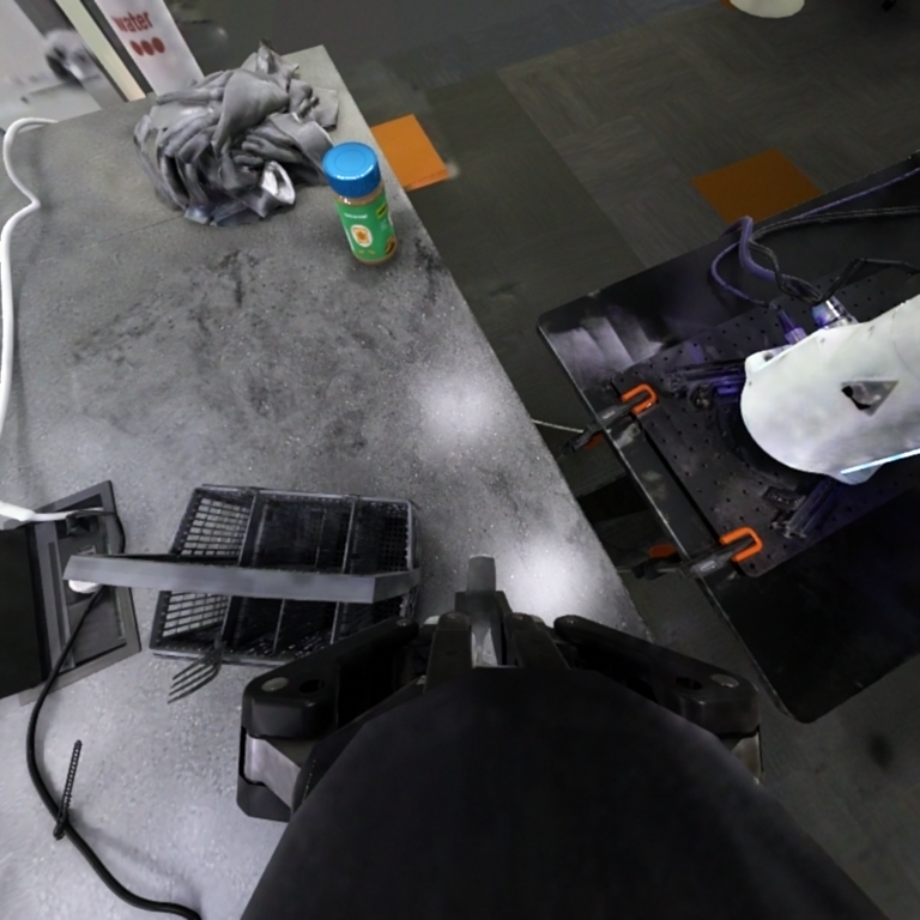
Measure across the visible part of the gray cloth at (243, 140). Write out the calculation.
Physical size ≈ 39.1 cm
Edges: (157, 188), (335, 90)
Size in pixels = √((335 − 157)² + (188 − 90)²) = 203 px
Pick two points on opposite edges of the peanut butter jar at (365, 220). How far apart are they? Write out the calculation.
Physical size ≈ 9.7 cm
Edges: (360, 197), (375, 264)
Size in pixels = √((375 − 360)² + (264 − 197)²) = 69 px
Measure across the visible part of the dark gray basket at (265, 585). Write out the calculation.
Physical size ≈ 15.6 cm
Edges: (235, 665), (247, 486)
Size in pixels = √((247 − 235)² + (665 − 486)²) = 179 px
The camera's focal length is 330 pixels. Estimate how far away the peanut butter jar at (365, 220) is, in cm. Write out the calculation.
Distance = focal length × physical size / size in pixels = 330 × 9.7 / 69 = 46.4 cm
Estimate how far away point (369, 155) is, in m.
0.436
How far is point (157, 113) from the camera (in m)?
0.554
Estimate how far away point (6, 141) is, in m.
0.607
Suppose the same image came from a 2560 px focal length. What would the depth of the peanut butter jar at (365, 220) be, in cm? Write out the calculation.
Distance = focal length × physical size / size in pixels = 2560 × 9.7 / 69 = 359.9 cm
